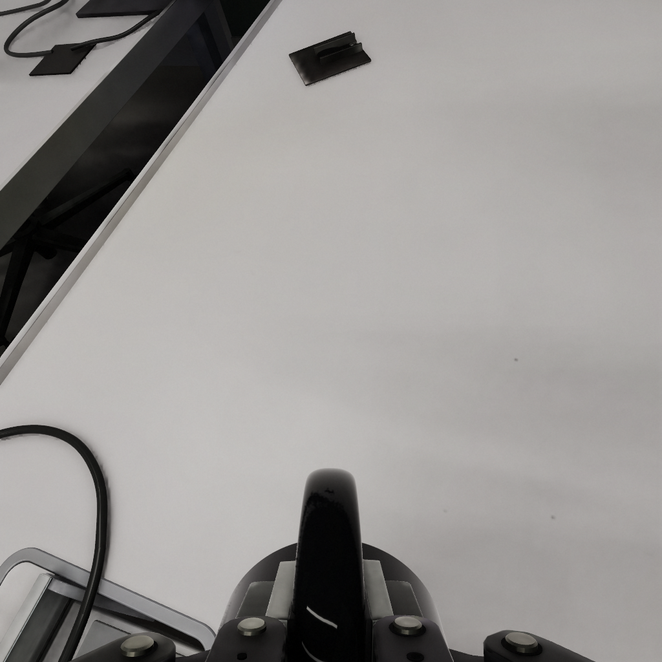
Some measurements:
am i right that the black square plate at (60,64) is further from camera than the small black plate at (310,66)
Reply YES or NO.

YES

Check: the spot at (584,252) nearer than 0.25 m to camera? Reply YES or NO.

NO

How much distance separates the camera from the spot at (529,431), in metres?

0.284

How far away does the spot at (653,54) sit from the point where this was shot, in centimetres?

44.9

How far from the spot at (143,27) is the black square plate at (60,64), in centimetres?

12.6

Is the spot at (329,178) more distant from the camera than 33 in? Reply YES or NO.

NO

